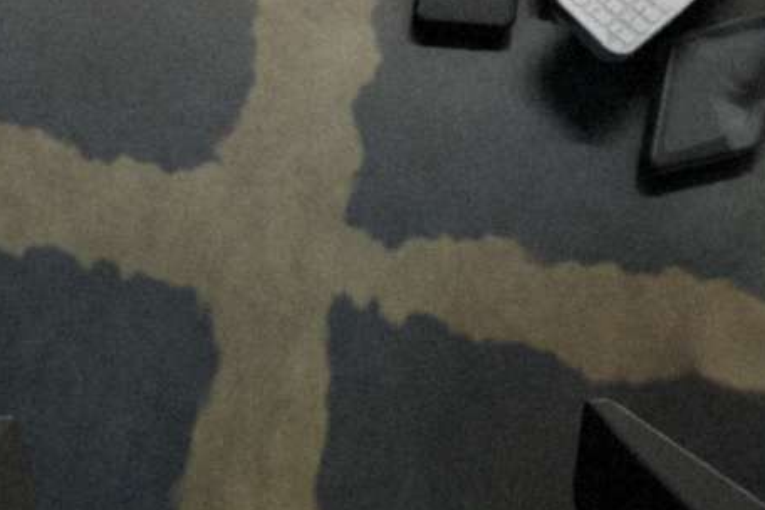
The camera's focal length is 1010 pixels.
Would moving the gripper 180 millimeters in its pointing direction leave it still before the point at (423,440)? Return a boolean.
True
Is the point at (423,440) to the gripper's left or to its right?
Right
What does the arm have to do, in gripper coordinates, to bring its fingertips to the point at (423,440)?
Right 67 millimeters, down 272 millimeters, forward 298 millimeters
